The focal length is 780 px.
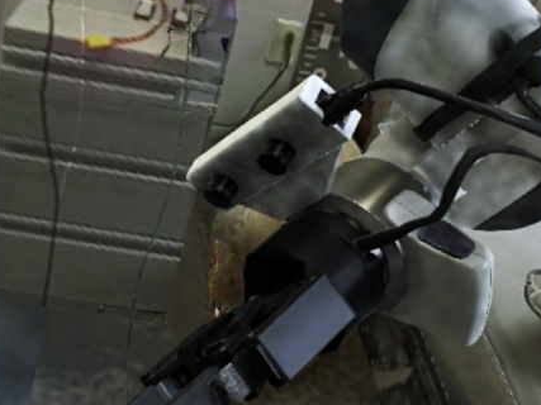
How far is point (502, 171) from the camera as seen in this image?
1.472 ft

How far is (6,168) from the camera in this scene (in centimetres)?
140.4

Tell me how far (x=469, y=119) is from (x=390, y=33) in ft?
0.216

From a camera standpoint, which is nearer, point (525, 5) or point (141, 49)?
point (525, 5)

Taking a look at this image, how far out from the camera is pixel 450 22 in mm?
435

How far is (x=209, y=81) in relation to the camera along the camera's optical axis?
4.370ft

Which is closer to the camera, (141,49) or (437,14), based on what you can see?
(437,14)

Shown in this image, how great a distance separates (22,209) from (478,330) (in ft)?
3.759

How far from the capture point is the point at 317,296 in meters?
0.385

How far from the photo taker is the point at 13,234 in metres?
1.471

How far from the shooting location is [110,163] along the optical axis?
4.608ft

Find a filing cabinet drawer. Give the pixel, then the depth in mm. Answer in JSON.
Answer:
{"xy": [44, 53], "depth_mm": 1279}

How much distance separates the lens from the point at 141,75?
1.315m

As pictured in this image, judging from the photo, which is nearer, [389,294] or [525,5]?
[525,5]

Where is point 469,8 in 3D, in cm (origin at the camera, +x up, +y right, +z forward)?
(10.8, 10.9, 43.5)

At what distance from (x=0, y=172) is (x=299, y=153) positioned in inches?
42.64

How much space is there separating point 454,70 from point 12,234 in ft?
3.944

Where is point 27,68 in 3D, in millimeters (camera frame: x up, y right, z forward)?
(228, -416, 1290)
